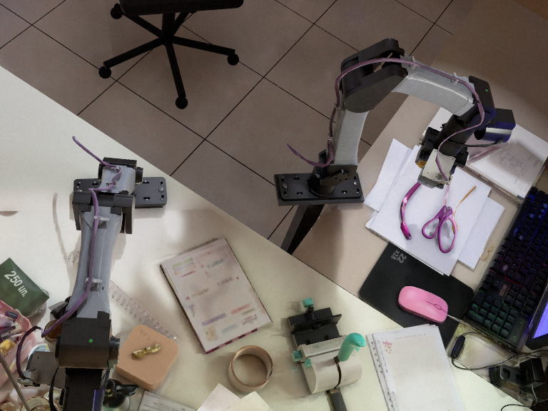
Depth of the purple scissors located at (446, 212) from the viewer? Approximately 158 centimetres.
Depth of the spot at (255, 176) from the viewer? Approximately 247 centimetres.
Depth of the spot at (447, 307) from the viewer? Approximately 148 centimetres.
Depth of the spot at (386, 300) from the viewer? Approximately 148 centimetres.
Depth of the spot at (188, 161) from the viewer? Approximately 244 centimetres.
